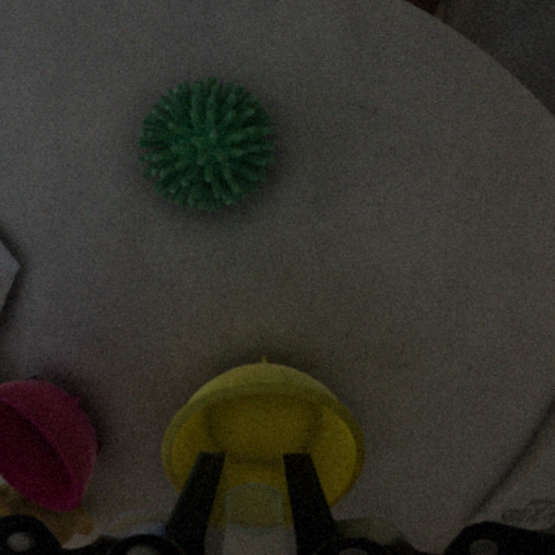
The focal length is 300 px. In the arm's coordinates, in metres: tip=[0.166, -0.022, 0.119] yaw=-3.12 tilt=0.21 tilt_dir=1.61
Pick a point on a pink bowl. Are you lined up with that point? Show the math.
Pink bowl: at (14, 416)
Going straight down, the gripper lands at: (256, 421)
Error right in the picture ≈ -0.114 m
Error up in the picture ≈ -0.013 m
Picture right, in the arm's axes = (cos(yaw), sin(yaw)) = (cos(-3.12), sin(-3.12)) = (-1.000, -0.022)
Picture up, in the arm's axes = (-sin(yaw), cos(yaw)) = (0.022, -1.000)
Move = error right × picture right + error up × picture up = -0.114 × (-1.000, -0.022) + (-0.013) × (0.022, -1.000) = (0.114, 0.016) m
Target = tip + move = (0.166, -0.022) + (0.114, 0.016) = (0.280, -0.006) m
Distance to move = √(0.114² + 0.016²) = 0.115 m
Lined up (within 0.02 m)? 0.115 ≥ 0.02, so no
